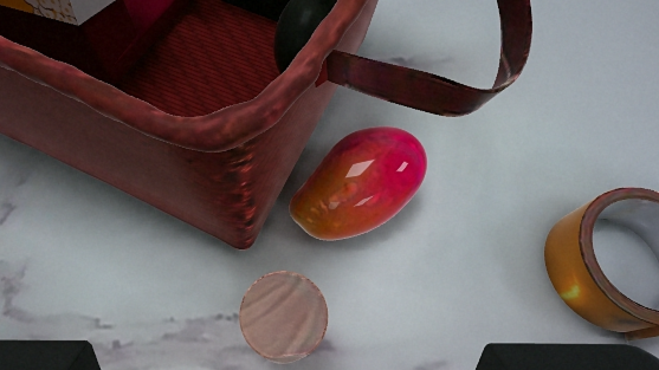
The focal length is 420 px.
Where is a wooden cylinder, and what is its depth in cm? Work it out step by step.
Pixel: (266, 320)
Endpoints: (252, 284), (315, 348)
Span in the image = √((315 - 252)² + (348 - 284)²) = 90 px
Real span ≈ 4.3 cm
Depth = focal length · real span / span in the image = 420 · 4.3 / 90 = 20.1 cm
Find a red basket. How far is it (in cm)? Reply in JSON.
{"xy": [185, 102], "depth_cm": 36.0}
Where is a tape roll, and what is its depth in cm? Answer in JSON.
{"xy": [583, 274], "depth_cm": 27.6}
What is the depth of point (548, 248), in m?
0.312
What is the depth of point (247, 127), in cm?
15.9
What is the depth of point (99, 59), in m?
0.336
